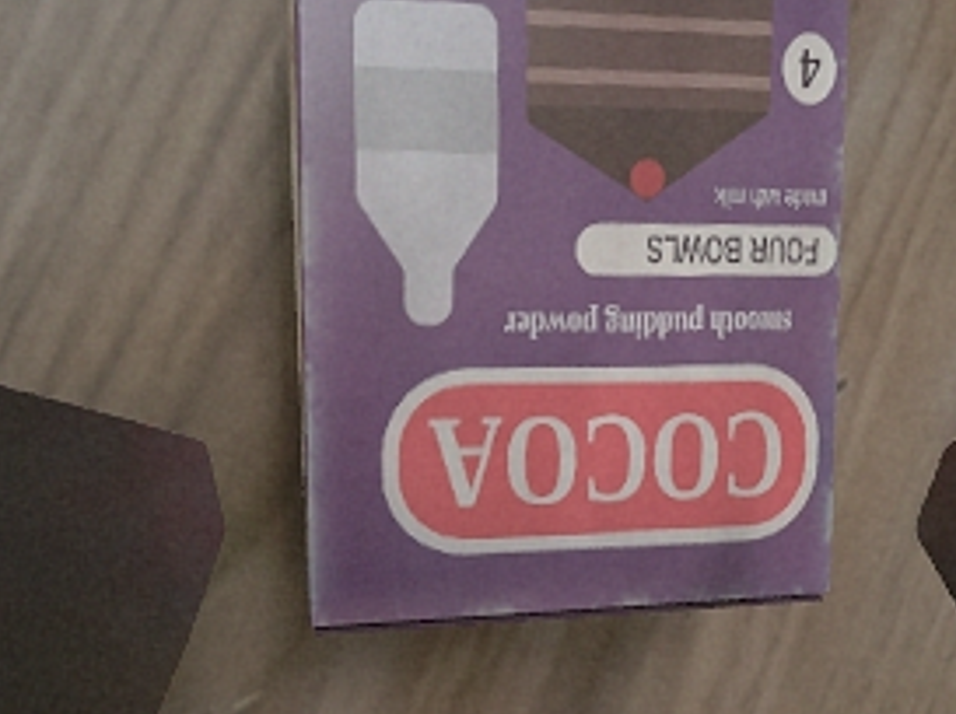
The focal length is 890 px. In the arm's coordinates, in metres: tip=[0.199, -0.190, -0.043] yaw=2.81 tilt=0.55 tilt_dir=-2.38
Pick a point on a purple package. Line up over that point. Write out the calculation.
Purple package: pixel (579, 155)
Going straight down, the gripper lands at: (491, 439)
Error right in the image ≈ 0.011 m
Error up in the image ≈ 0.036 m
Image right, in the arm's axes = (cos(yaw), sin(yaw)) = (cos(2.81), sin(2.81)) = (-0.946, 0.326)
Image up, in the arm's axes = (-sin(yaw), cos(yaw)) = (-0.326, -0.946)
Move = error right × image right + error up × image up = 0.011 × (-0.946, 0.326) + 0.036 × (-0.326, -0.946) = (-0.022, -0.030) m
Goal = tip + move = (0.199, -0.190) + (-0.022, -0.030) = (0.177, -0.220) m
Length of the move = √((-0.022)² + (-0.030)²) = 0.037 m
Already lined up (within 0.02 m)? 0.037 ≥ 0.02, so no
